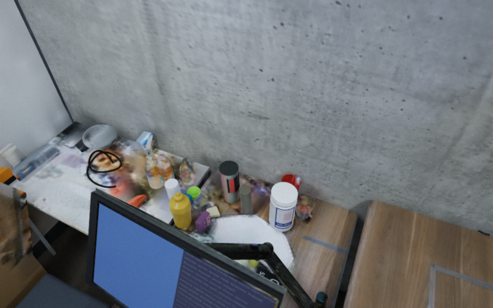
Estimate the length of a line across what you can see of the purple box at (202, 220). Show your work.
Real size ~ 8.8 cm
Endpoints: (196, 229), (209, 213)
Size in the image = sqrt((209 - 196)**2 + (229 - 213)**2) = 21 px
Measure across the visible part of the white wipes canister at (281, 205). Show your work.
Real size ~ 10.8 cm
Endpoints: (269, 205), (296, 207)
Size in the image = sqrt((296 - 269)**2 + (207 - 205)**2) = 27 px
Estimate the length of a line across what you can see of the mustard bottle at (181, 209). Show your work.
Real size ~ 8.4 cm
Endpoints: (170, 210), (190, 209)
Size in the image = sqrt((190 - 170)**2 + (210 - 209)**2) = 20 px
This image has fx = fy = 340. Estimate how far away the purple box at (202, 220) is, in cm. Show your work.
Depth = focal length * real size / size in the image = 340 * 8.8 / 21 = 142.5 cm
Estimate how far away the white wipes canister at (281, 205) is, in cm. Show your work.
Depth = focal length * real size / size in the image = 340 * 10.8 / 27 = 136.0 cm
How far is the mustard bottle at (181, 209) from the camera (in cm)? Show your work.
Depth = focal length * real size / size in the image = 340 * 8.4 / 20 = 142.8 cm
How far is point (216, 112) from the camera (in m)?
1.527
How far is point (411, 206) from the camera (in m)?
1.387
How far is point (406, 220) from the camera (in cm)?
135.4
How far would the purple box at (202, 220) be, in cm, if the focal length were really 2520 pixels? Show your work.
Depth = focal length * real size / size in the image = 2520 * 8.8 / 21 = 1056.0 cm
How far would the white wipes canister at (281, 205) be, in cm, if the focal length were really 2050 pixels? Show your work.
Depth = focal length * real size / size in the image = 2050 * 10.8 / 27 = 820.0 cm
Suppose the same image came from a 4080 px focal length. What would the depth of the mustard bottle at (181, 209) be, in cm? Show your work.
Depth = focal length * real size / size in the image = 4080 * 8.4 / 20 = 1713.6 cm
